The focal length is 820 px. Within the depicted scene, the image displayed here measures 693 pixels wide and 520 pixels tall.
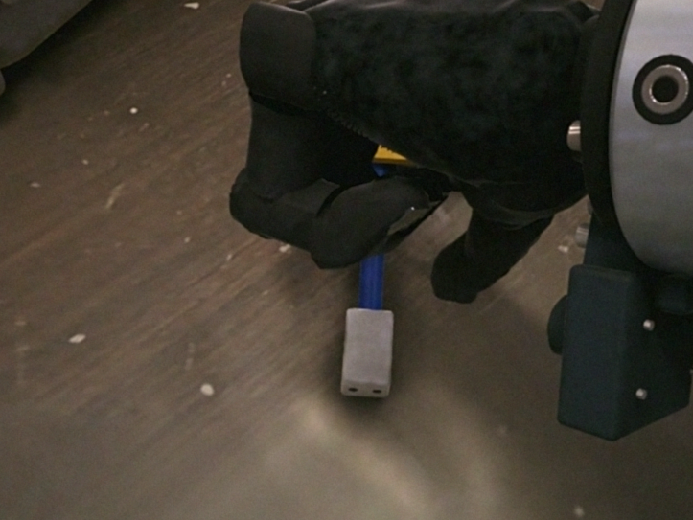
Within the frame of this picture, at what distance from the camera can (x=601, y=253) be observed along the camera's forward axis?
18.6 centimetres

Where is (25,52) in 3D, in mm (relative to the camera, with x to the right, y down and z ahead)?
(-164, -106, 419)

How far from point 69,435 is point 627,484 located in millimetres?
230

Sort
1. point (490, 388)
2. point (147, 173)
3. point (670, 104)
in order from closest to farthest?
1. point (670, 104)
2. point (490, 388)
3. point (147, 173)

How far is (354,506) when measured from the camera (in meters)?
0.33

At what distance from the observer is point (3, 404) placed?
34.5cm

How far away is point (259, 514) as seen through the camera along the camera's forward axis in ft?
1.07

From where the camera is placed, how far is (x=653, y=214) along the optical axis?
162 millimetres

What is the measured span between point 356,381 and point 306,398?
2.7cm

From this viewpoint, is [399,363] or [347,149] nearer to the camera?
[347,149]

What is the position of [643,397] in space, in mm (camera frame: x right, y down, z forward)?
(67, 31, 185)

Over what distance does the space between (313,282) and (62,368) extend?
0.12 metres

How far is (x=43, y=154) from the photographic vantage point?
0.41m

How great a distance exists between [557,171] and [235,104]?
0.26 metres

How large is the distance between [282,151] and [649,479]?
0.714ft

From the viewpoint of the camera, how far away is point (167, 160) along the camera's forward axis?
410 mm

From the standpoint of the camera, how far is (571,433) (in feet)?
1.13

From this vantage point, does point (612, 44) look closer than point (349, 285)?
Yes

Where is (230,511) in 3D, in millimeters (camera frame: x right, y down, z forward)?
(-46, 100, 326)

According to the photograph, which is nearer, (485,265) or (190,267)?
(485,265)

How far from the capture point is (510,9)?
0.19m

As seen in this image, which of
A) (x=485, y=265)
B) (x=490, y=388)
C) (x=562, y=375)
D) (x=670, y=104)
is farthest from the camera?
(x=490, y=388)

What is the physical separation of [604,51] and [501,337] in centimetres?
21.7
